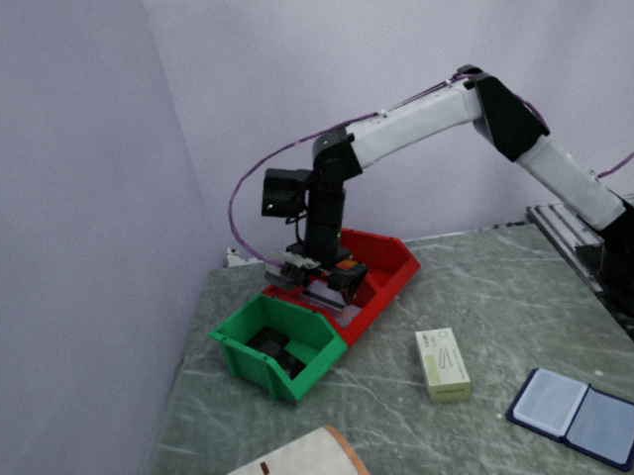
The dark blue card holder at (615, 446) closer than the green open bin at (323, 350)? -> Yes.
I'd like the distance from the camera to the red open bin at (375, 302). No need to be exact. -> 34 in.
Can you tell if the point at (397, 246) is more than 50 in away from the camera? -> No.
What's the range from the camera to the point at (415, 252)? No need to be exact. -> 41 in.
